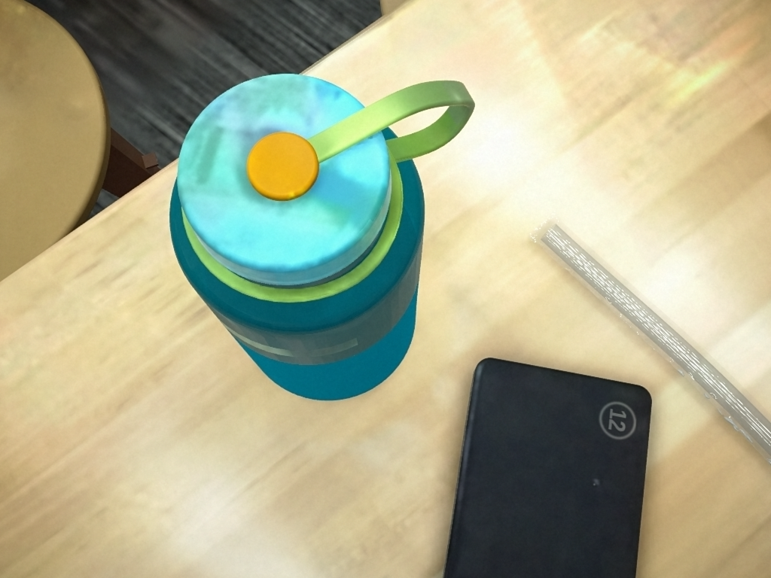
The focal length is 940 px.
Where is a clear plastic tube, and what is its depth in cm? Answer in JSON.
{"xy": [735, 413], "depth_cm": 47.6}
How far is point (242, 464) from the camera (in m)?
0.483
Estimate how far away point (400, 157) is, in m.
0.331
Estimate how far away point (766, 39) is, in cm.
54.1
